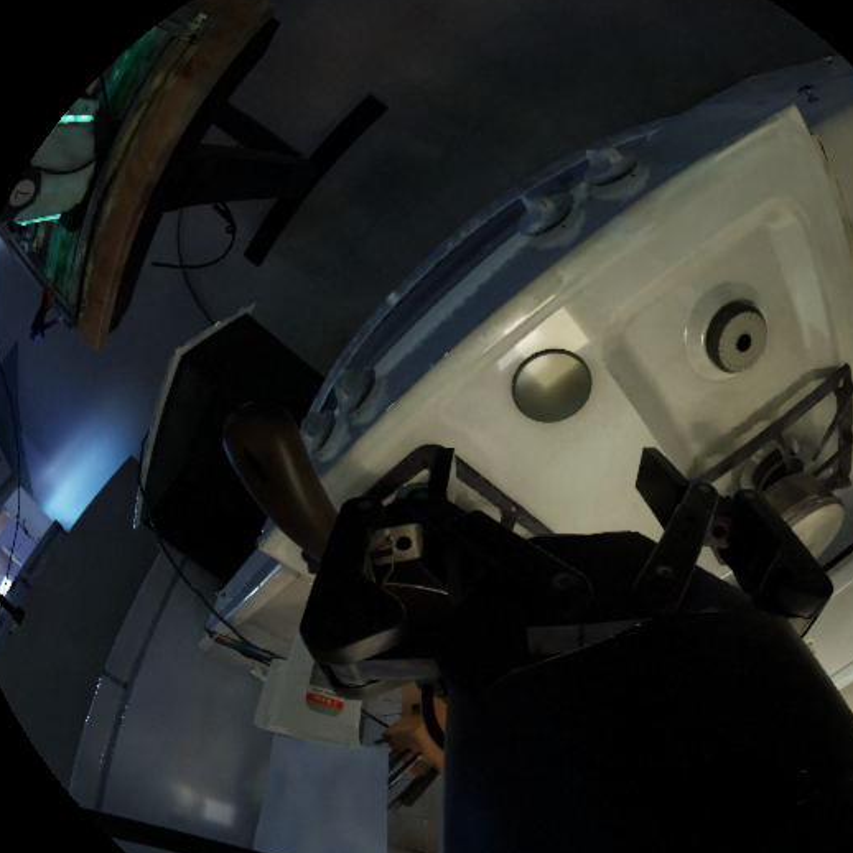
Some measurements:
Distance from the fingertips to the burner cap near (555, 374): 12.3 cm.
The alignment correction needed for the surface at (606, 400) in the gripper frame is 7.5 cm right and 1.2 cm down.
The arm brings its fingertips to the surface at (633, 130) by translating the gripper 13.1 cm right, 27.6 cm up and 22.8 cm forward.
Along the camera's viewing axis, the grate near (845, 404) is 26.6 cm out.
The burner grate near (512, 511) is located 20.1 cm from the end effector's fingertips.
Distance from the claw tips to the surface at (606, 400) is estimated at 15.2 cm.
